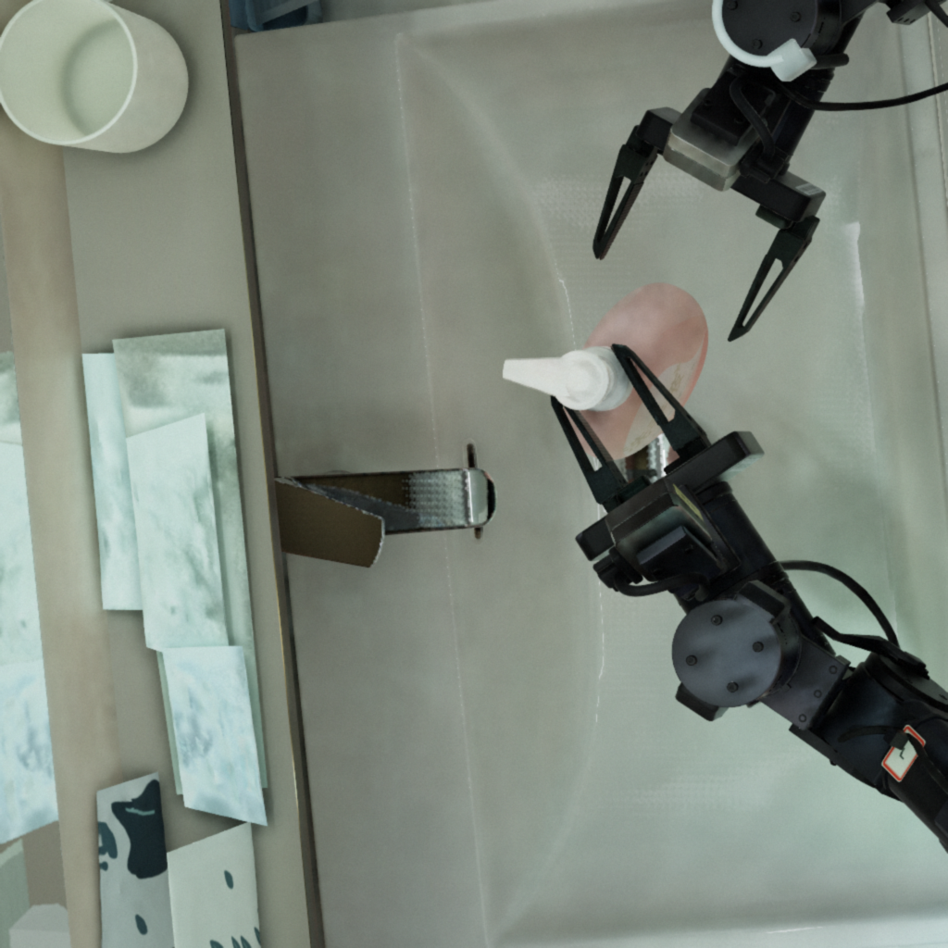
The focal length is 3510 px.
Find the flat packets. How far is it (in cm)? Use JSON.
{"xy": [173, 479], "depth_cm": 190.8}
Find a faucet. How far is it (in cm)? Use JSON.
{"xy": [319, 534], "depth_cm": 201.9}
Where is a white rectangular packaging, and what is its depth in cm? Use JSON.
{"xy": [212, 883], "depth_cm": 187.6}
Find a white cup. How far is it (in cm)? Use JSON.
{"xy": [62, 56], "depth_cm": 193.0}
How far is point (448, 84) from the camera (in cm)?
219.6
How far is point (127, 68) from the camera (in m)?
1.932
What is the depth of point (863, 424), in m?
2.203
